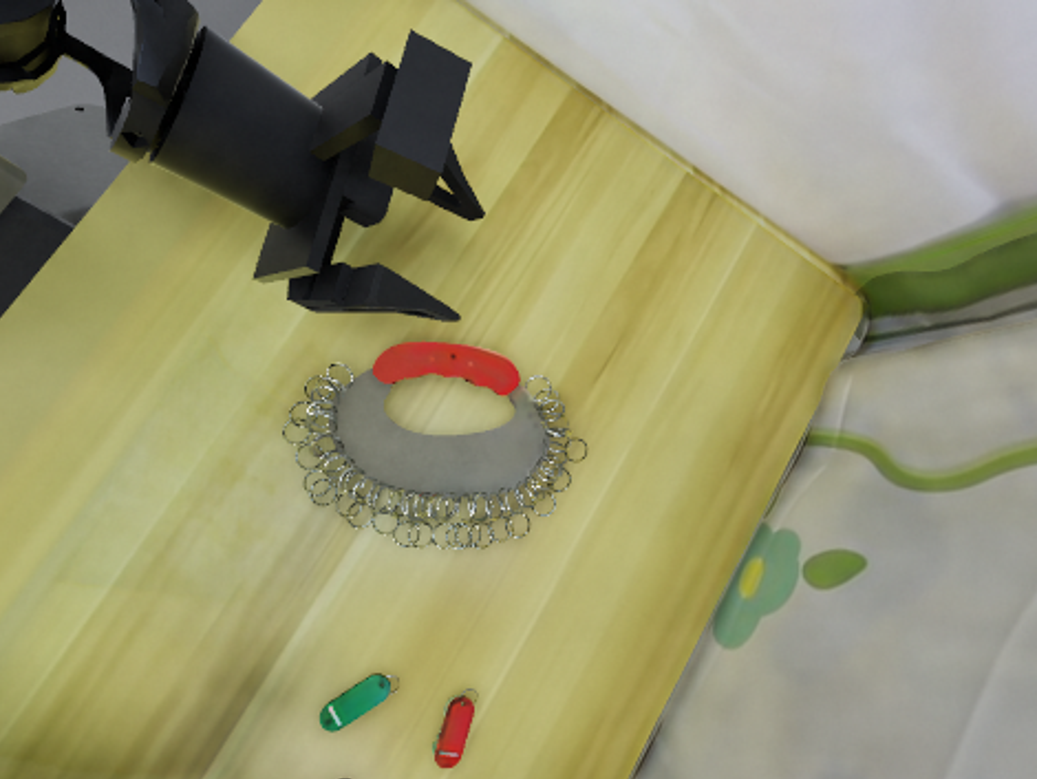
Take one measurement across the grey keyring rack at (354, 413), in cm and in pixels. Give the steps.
True span ≈ 17.1 cm
Edge pixels: (434, 342), (434, 542)
Span in the image = 542 - 342 = 200 px
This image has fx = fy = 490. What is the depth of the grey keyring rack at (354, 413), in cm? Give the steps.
Depth = focal length × true span / span in the image = 490 × 17.1 / 200 = 41.9 cm
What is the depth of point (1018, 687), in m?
0.225
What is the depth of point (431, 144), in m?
0.164
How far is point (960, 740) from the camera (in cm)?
23.4
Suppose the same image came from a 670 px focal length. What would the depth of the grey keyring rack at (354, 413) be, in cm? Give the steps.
Depth = focal length × true span / span in the image = 670 × 17.1 / 200 = 57.3 cm
